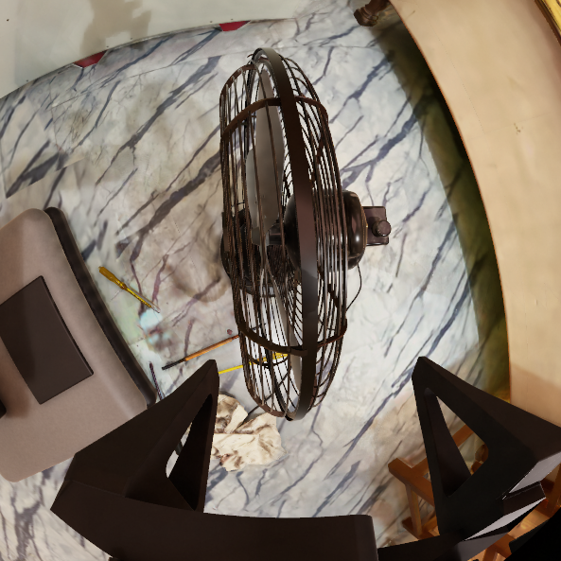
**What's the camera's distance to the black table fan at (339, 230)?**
17.9 cm

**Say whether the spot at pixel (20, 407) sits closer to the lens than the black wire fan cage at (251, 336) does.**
no

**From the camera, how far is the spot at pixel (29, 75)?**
44.1 cm

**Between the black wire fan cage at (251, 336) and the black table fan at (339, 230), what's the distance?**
9.6 cm

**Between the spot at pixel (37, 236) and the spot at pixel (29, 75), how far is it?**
47.8 cm

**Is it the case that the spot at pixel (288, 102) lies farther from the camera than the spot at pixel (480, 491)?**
yes

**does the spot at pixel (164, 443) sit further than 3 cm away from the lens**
yes

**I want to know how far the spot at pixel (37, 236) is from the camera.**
41.2 cm

